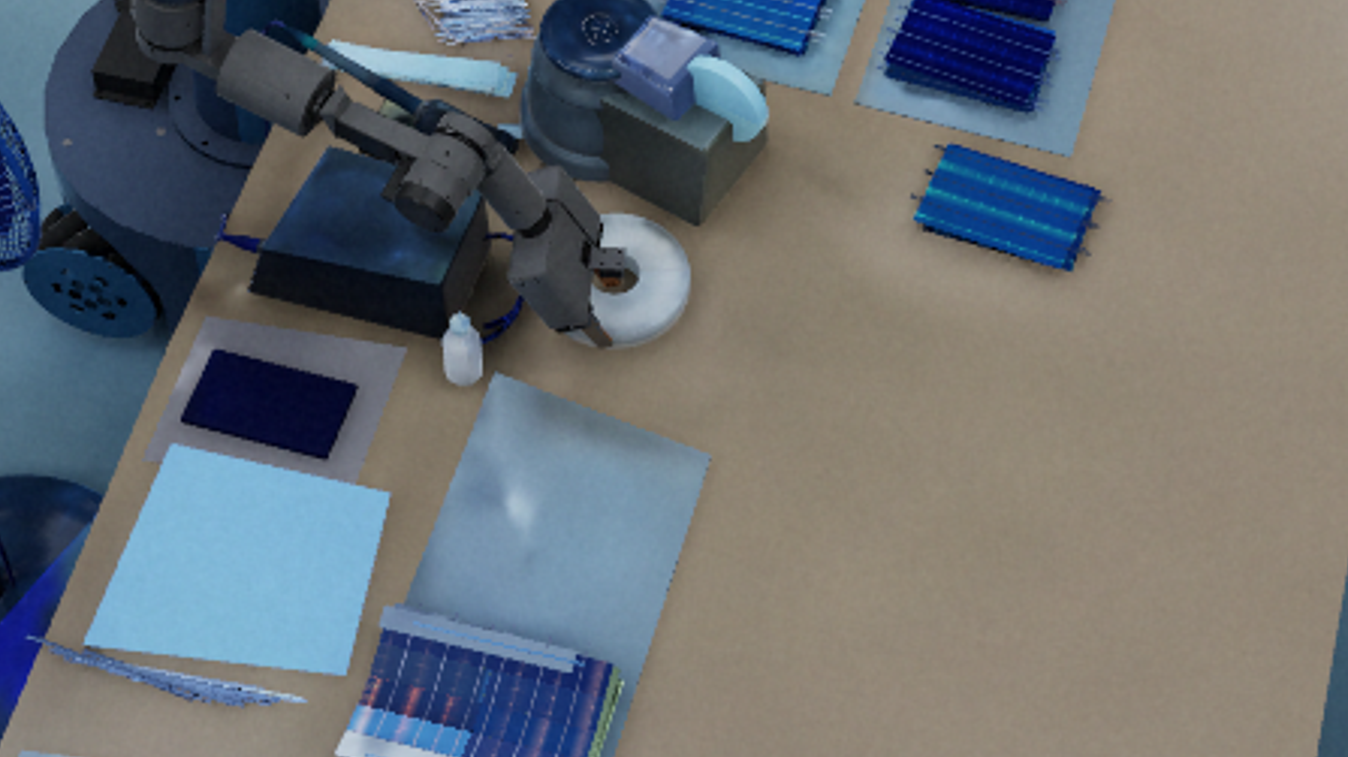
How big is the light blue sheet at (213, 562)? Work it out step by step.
Physical span ≈ 24.0 cm
Edge pixels: (127, 543), (364, 597)
Span in the image = √((364 - 127)² + (597 - 543)²) = 243 px
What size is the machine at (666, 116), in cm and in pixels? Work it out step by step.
Physical span ≈ 26.2 cm
Edge pixels: (531, 49), (753, 160)
Span in the image = √((753 - 531)² + (160 - 49)²) = 248 px
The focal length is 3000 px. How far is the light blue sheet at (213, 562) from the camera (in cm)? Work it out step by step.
Depth = focal length × physical span / span in the image = 3000 × 24.0 / 243 = 296.3 cm
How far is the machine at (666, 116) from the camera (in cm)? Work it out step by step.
Depth = focal length × physical span / span in the image = 3000 × 26.2 / 248 = 316.9 cm
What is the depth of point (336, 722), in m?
2.77
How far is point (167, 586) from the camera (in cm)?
286.6
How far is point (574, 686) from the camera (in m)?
2.76
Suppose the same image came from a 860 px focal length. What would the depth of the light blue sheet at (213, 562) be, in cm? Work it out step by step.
Depth = focal length × physical span / span in the image = 860 × 24.0 / 243 = 84.9 cm
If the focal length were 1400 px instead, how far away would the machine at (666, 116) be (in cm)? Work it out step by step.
Depth = focal length × physical span / span in the image = 1400 × 26.2 / 248 = 147.9 cm
